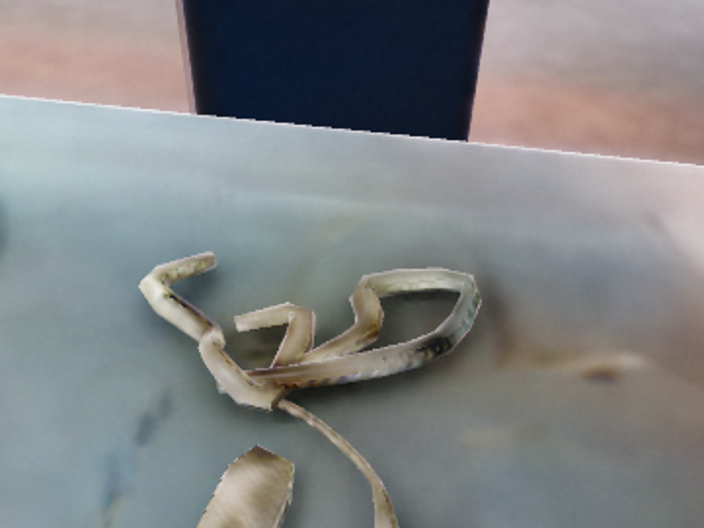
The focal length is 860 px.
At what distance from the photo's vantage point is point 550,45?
1398 millimetres

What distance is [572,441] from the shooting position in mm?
164

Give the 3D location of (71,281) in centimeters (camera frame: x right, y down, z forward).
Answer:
(-6.2, 0.4, 19.2)

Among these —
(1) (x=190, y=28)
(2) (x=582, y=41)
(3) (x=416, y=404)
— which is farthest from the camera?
(2) (x=582, y=41)

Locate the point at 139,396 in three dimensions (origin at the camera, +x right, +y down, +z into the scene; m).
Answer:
(-0.042, 0.026, 0.169)

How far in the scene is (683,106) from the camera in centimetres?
128.2

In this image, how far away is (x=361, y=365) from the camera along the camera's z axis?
16.4 cm

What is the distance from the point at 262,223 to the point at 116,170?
0.043 m

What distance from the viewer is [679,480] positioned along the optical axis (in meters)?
0.158

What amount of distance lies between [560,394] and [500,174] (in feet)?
0.239

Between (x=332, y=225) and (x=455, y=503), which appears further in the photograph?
(x=332, y=225)

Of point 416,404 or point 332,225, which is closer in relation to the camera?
point 416,404

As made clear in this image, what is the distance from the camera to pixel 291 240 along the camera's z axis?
204mm

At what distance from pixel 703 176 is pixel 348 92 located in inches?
11.15

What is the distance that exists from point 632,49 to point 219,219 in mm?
1325

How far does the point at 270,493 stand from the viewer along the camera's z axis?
15.0 centimetres

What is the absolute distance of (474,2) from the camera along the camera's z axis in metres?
0.465
